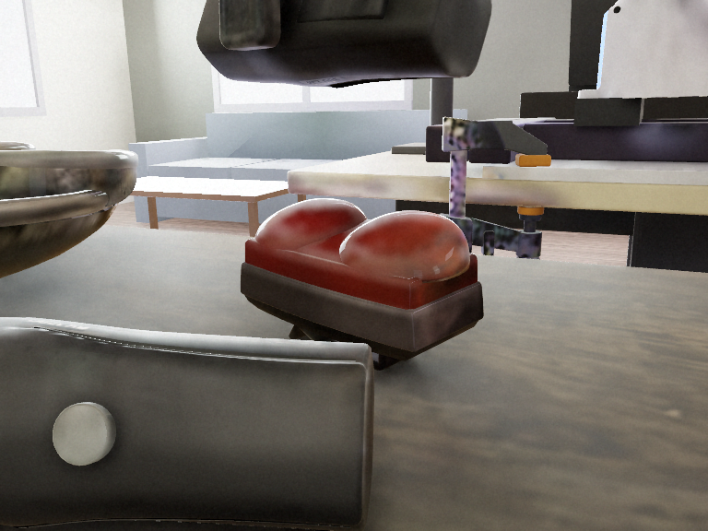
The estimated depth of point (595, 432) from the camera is 129 mm.
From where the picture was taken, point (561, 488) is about 111 mm away.
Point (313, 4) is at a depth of 179 mm.
